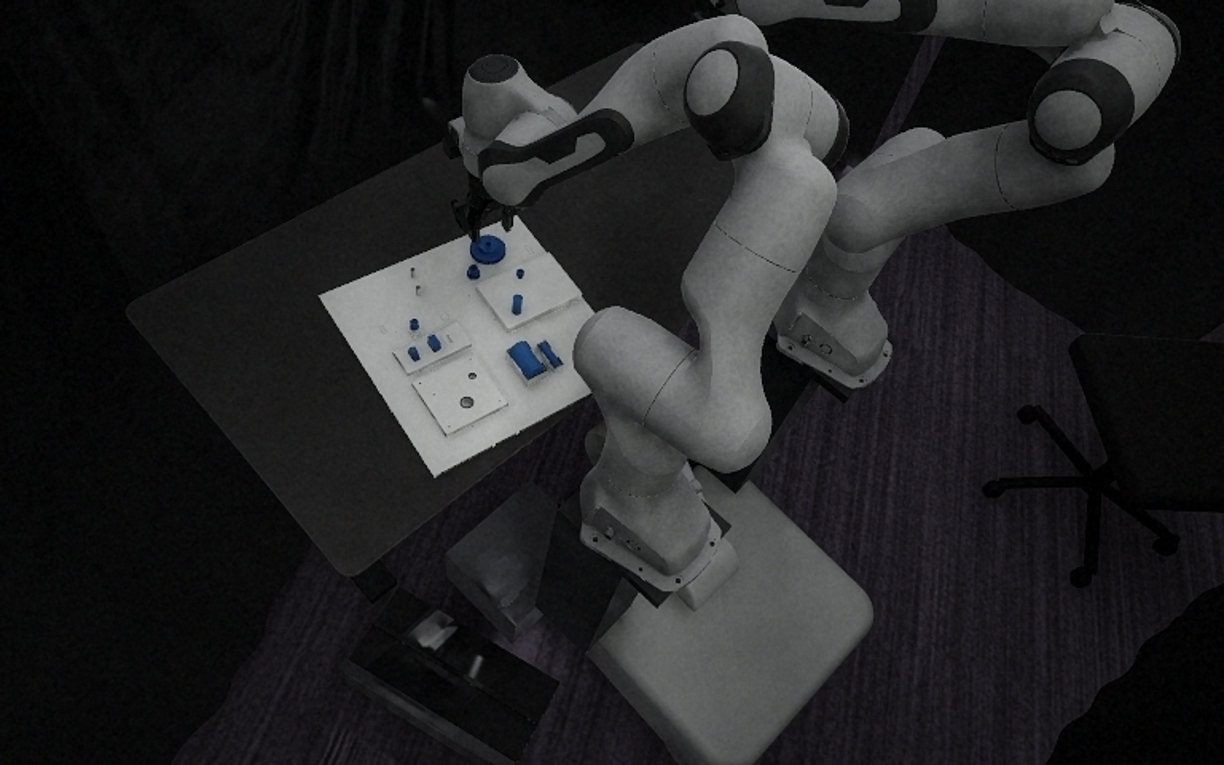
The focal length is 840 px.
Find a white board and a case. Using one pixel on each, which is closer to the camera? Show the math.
White board: at (448, 424), depth ≈ 129.4 cm
Case: at (442, 654), depth ≈ 173.3 cm
Compare the depths: 129.4 < 173.3
Closer: white board
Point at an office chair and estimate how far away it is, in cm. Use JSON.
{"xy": [1154, 442], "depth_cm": 185.0}
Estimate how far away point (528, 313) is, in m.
1.420
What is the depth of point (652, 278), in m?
1.527
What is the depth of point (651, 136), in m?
1.046
